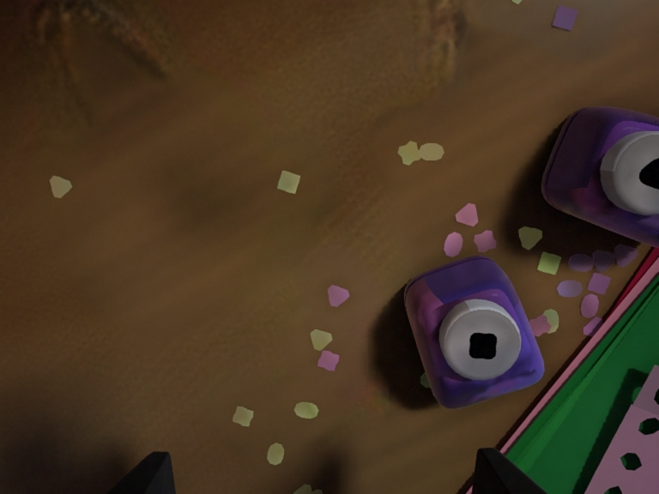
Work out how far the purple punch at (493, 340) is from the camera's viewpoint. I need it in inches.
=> 4.9 inches.
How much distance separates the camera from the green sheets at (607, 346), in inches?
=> 6.0 inches.
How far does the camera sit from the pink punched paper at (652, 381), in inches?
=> 5.7 inches.
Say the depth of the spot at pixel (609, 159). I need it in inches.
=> 4.7 inches.
